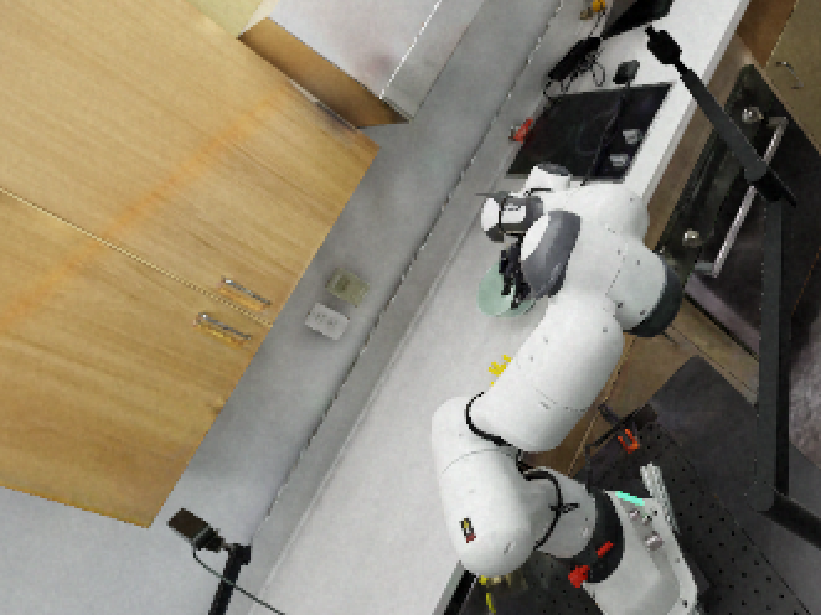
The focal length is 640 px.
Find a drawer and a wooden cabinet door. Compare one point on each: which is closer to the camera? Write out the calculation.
Drawer: at (755, 35), depth ≈ 166.8 cm
Wooden cabinet door: at (125, 97), depth ≈ 114.8 cm
Comparison: 114.8 < 166.8
Answer: wooden cabinet door
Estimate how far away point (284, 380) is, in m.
1.720
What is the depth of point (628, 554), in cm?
92.3
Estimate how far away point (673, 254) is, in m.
1.547
